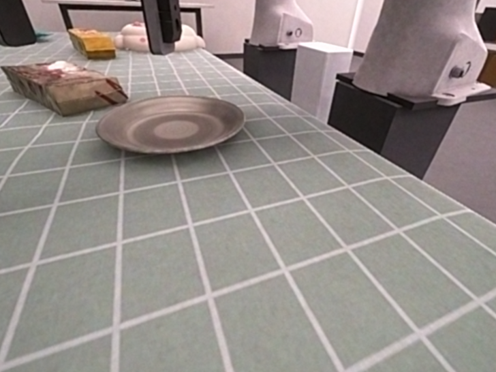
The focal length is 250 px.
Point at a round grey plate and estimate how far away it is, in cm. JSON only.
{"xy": [176, 122], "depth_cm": 27.4}
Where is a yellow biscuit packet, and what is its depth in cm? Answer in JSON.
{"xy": [81, 41], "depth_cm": 51.2}
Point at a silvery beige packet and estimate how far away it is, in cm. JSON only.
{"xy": [90, 89], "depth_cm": 28.5}
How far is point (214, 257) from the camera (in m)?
0.134
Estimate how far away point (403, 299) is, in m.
0.118
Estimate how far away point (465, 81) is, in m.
0.400
